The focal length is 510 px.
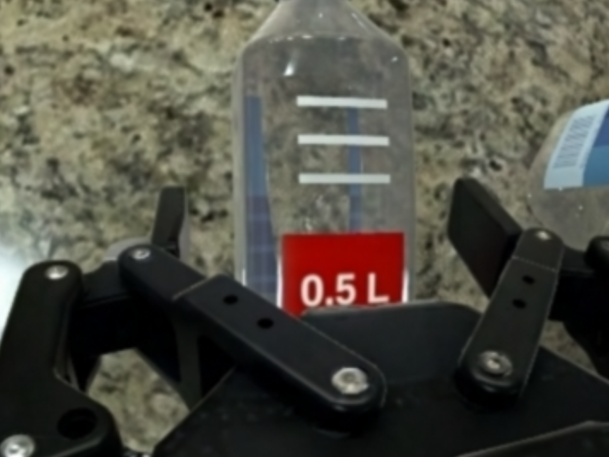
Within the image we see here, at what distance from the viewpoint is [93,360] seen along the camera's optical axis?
0.361 ft

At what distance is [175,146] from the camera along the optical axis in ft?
0.684

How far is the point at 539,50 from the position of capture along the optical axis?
234 mm

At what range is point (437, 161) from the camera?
227 millimetres

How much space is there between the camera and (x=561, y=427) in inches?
2.88

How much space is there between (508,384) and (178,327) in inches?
2.36

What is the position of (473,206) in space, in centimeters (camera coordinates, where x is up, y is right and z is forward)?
(0.6, 5.1, 15.0)

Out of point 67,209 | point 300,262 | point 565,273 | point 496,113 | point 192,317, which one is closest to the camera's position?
point 192,317

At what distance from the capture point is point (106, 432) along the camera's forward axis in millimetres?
67

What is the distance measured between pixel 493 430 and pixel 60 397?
6.8cm

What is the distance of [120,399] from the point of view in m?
0.209

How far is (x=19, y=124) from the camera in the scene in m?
0.197

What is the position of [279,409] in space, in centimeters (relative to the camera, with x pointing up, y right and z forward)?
(-2.8, -0.3, 7.7)

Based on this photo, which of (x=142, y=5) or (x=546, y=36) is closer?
(x=142, y=5)

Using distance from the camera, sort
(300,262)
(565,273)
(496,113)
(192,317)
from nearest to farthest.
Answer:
(192,317) < (565,273) < (300,262) < (496,113)

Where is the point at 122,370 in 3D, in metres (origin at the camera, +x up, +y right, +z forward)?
(-0.063, -0.078, 0.209)

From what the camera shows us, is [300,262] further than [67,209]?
No

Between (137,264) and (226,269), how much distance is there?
0.109m

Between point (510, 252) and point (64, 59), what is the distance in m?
0.191

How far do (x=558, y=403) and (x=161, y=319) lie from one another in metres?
0.085

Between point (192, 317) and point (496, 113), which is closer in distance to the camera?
point (192, 317)

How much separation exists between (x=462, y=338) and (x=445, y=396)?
16 mm

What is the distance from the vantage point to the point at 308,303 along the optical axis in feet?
0.517
